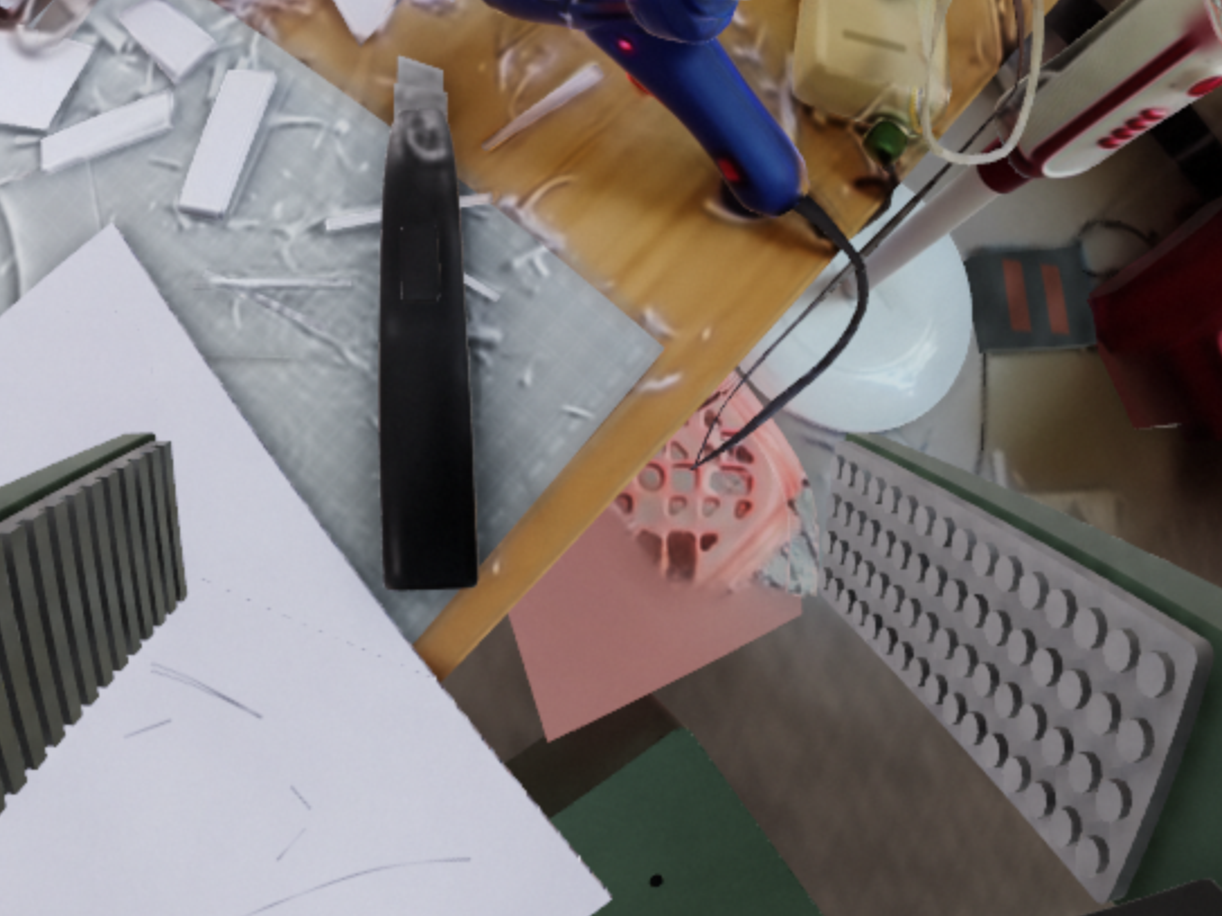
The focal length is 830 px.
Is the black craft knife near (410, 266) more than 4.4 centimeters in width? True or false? false
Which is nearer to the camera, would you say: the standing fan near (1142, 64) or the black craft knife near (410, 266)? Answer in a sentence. Between the black craft knife near (410, 266) and the standing fan near (1142, 64), the nearer to the camera turns out to be the black craft knife.
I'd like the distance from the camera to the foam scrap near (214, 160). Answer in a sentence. From the lens, the foam scrap near (214, 160) is about 26.2 centimeters away.
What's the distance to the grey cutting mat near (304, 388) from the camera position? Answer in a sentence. From where the picture was taken, the grey cutting mat near (304, 388) is about 26.6 centimeters away.
